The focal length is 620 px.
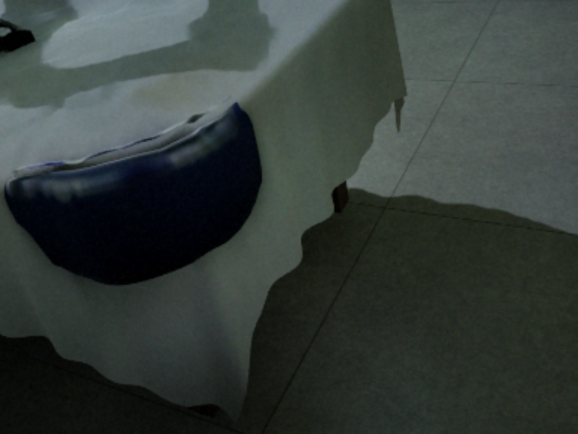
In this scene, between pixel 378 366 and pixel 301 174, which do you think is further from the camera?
pixel 378 366

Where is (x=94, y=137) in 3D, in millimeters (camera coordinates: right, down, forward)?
(-221, -90, 695)

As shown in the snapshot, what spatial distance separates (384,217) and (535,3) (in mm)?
1211

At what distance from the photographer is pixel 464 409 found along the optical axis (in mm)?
938

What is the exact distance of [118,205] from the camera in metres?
0.611

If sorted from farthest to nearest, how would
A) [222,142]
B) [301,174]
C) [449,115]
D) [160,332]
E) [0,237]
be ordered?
[449,115] > [301,174] > [160,332] > [0,237] > [222,142]

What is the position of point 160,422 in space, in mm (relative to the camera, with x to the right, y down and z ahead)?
(-210, 336, 1005)

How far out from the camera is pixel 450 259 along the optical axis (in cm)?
119.5

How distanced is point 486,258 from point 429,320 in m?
0.190

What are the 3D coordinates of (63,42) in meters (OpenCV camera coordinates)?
(-0.363, -0.281, 0.989)

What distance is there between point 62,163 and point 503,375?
28.49 inches

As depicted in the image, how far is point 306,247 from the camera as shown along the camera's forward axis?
129.3 cm

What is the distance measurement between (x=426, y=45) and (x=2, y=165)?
5.162 feet

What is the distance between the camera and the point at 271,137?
769 mm

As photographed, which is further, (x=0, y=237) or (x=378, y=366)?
(x=378, y=366)

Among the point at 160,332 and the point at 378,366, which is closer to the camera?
the point at 160,332

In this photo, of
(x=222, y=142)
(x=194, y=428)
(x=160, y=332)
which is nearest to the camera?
(x=222, y=142)

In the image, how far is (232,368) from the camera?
826 millimetres

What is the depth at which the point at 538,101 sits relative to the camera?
1.598 meters

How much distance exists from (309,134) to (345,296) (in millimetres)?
425

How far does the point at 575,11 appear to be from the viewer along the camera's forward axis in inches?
78.39

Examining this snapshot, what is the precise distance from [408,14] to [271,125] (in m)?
1.630

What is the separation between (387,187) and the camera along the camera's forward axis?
1.414m
